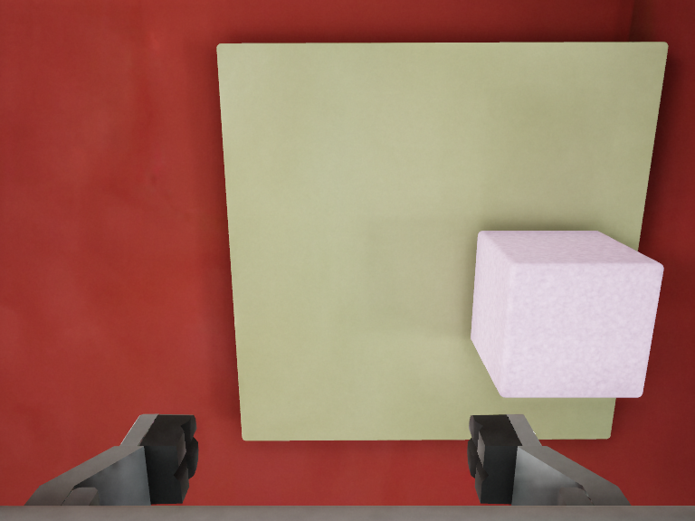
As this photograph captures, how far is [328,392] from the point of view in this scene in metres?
0.289

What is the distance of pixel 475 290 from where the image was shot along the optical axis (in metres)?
0.268

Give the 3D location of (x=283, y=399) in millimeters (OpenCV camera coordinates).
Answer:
(-34, 74, 291)

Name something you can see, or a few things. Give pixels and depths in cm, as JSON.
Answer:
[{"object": "beige slab", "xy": [321, 205], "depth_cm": 26.2}, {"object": "pink block", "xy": [549, 328], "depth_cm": 21.7}]

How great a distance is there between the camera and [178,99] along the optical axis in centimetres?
26.8

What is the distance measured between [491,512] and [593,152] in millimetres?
200

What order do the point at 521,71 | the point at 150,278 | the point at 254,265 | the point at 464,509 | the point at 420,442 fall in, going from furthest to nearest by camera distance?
the point at 420,442 → the point at 150,278 → the point at 254,265 → the point at 521,71 → the point at 464,509

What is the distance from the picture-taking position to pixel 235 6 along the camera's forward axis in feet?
0.840

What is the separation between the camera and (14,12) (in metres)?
0.257

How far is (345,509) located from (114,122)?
23.3cm

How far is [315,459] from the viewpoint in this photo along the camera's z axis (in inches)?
12.78

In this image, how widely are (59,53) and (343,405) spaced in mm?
224

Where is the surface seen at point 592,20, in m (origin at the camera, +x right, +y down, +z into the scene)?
(0.115, -0.113, 0.258)

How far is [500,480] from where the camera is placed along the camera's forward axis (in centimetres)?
14.1

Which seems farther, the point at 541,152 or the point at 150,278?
the point at 150,278

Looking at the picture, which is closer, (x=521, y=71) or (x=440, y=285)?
(x=521, y=71)

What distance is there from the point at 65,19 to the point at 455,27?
0.184 meters

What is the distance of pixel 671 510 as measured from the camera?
104mm
